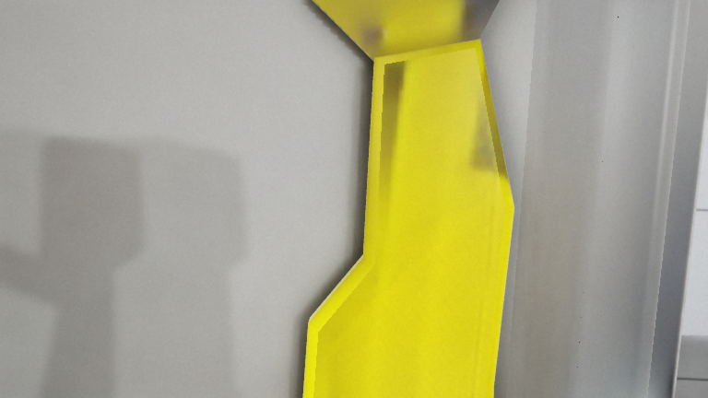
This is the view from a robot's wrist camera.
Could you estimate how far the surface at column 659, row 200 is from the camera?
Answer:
The surface at column 659, row 200 lies at roughly 115 mm from the camera.
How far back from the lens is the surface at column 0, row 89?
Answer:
The distance from the camera to the surface at column 0, row 89 is 125 mm.
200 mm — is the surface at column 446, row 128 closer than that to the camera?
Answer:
yes
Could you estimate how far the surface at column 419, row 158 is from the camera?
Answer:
Looking through the camera, the surface at column 419, row 158 is about 115 mm away.
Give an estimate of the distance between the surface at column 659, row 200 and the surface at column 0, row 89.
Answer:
Measured point to point, the surface at column 659, row 200 and the surface at column 0, row 89 are 157 mm apart.
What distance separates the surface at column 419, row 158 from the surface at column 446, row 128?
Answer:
Going straight from the surface at column 419, row 158 to the surface at column 446, row 128 covers 9 mm.
